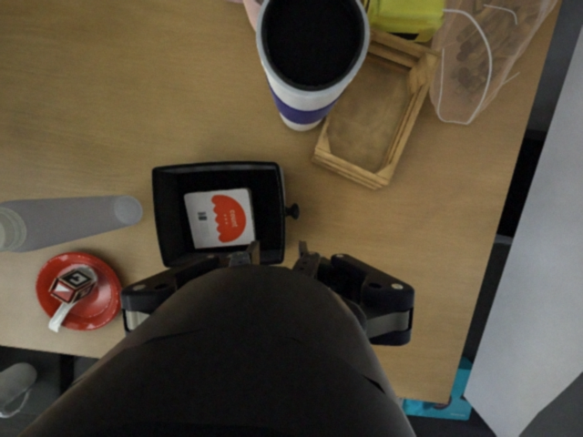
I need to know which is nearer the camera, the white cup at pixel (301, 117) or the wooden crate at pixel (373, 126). The white cup.
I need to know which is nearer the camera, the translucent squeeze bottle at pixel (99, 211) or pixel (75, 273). The translucent squeeze bottle at pixel (99, 211).
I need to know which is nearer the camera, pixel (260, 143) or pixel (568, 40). Pixel (260, 143).
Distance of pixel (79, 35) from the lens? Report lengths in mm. 316 millimeters.
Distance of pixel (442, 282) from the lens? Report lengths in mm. 369 millimeters.
